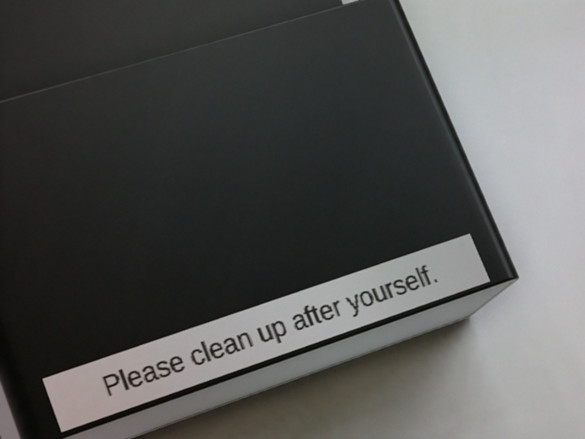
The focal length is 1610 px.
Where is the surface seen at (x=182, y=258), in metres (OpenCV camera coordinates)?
(-0.025, 0.009, 0.366)

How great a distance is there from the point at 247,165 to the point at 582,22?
0.424 ft

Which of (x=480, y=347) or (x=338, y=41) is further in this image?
(x=480, y=347)

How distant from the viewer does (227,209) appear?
372 mm

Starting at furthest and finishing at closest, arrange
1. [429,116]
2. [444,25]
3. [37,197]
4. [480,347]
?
1. [444,25]
2. [480,347]
3. [429,116]
4. [37,197]

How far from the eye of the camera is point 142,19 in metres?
0.422

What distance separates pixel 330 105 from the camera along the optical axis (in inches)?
15.19

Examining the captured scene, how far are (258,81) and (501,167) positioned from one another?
0.085 metres

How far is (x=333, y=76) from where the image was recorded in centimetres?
38.8

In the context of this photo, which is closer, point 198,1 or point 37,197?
point 37,197

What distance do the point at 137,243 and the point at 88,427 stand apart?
4.4 centimetres

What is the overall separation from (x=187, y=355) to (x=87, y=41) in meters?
0.100

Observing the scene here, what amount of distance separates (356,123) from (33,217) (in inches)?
3.18

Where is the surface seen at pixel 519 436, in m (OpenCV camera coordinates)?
(0.058, 0.056, 0.413)

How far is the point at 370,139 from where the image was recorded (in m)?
0.385

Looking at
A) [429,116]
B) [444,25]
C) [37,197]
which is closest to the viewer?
[37,197]

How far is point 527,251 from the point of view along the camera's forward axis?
42.9 cm

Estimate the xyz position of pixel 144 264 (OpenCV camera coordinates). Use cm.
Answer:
(-3.4, 1.0, 36.3)

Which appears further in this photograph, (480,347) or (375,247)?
(480,347)

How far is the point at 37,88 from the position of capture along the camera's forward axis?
0.410 meters

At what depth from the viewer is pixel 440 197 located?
385mm

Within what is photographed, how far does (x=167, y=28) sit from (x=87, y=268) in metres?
0.089

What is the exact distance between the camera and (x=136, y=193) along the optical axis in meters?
0.368
